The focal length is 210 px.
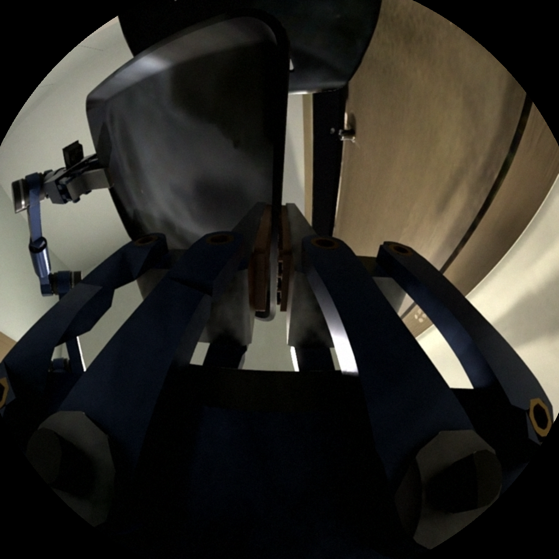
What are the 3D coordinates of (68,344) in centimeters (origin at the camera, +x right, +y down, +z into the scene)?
(-65.6, 20.1, 40.8)

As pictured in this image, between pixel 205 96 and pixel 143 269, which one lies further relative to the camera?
pixel 205 96

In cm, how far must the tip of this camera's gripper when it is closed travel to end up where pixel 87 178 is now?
23.3

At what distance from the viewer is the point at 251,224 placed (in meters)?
0.065

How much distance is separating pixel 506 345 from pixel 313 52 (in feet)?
1.667

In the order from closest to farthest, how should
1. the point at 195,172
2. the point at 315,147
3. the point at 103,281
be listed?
the point at 103,281 < the point at 195,172 < the point at 315,147

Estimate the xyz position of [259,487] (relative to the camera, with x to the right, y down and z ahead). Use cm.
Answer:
(-0.2, 1.7, 1.2)

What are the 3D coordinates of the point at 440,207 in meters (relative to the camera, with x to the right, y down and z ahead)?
(0.415, -0.186, 0.417)

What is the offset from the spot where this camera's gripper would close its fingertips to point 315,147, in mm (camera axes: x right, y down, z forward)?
(156, -535, 675)

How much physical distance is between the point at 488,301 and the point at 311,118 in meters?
0.833

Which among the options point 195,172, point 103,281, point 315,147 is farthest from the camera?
point 315,147

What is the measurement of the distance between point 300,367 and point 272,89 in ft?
0.336

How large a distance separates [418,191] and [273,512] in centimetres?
67.0

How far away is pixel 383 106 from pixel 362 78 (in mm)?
157

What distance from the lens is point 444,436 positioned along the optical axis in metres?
0.010

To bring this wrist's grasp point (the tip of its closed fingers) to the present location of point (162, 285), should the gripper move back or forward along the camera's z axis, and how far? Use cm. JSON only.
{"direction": "back", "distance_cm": 7.3}

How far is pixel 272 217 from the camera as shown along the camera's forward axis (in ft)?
0.304

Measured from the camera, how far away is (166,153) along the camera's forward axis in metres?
0.119

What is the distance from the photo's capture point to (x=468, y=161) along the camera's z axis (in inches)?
11.03

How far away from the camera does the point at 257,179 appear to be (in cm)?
10.3

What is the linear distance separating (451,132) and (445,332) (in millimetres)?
562

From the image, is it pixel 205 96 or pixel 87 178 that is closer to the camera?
pixel 205 96

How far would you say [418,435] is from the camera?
0.011 meters

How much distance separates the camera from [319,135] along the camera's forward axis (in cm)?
73.2

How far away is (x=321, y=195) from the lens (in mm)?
1002

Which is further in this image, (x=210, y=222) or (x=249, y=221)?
(x=210, y=222)

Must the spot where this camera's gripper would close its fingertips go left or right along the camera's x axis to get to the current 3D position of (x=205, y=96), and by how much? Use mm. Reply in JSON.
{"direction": "left", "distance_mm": 36}
